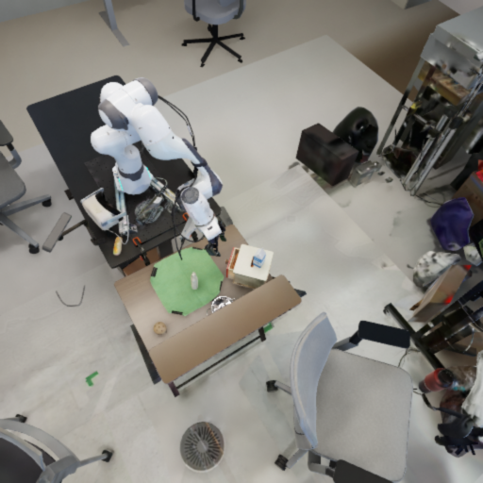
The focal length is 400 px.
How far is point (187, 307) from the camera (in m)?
1.731
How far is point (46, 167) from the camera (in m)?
3.018
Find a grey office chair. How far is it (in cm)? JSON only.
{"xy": [354, 410], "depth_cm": 176.7}
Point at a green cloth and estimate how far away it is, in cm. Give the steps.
Pixel: (168, 290)
Endpoints: (158, 296), (215, 264)
Apparent size = √((215 - 158)² + (296 - 264)²) = 65 px
True size ≈ 29.5 cm
Distance from the camera = focal length · true size / apparent size = 400 · 29.5 / 65 = 181.5 cm
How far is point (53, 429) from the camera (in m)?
2.096
